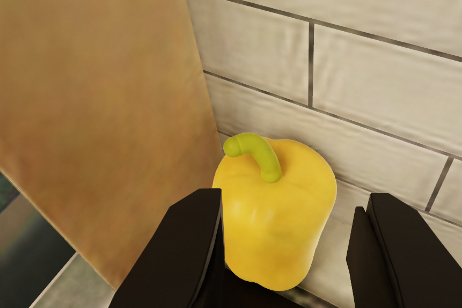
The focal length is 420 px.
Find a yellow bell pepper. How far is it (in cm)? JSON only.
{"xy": [287, 177], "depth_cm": 15.1}
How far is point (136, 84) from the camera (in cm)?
13.1
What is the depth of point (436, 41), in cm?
10.8
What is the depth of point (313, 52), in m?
0.130
